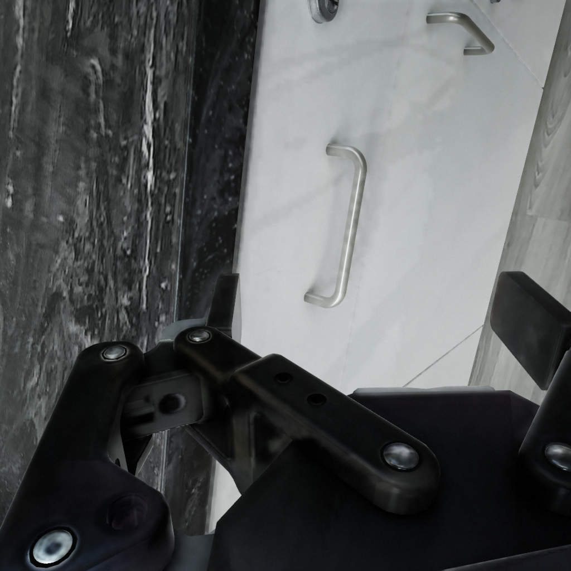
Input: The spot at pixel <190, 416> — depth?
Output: 11.4 cm
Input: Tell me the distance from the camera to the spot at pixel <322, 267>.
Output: 34.4 cm
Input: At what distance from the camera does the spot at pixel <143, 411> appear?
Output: 10.8 cm
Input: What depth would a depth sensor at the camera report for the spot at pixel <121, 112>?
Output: 23.1 cm
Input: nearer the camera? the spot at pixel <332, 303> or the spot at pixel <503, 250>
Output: the spot at pixel <332, 303>
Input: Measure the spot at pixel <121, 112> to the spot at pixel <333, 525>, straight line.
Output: 21.9 cm
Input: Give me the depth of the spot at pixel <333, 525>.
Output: 6.9 cm
